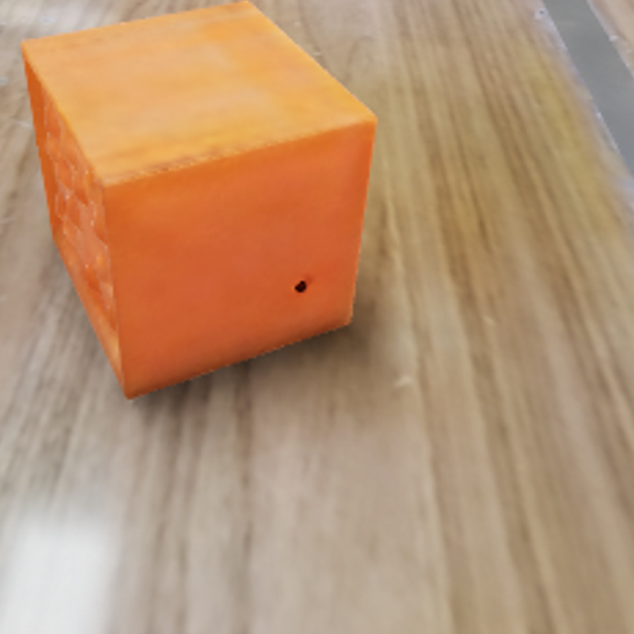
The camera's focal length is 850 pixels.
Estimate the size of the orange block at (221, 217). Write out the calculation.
Physical span ≈ 7.6 cm
Edge pixels: (184, 11), (247, 358)
Apparent span = √((247 - 184)² + (358 - 11)²) = 353 px
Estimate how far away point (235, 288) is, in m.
0.166
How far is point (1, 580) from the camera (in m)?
0.142
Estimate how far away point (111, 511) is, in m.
0.152
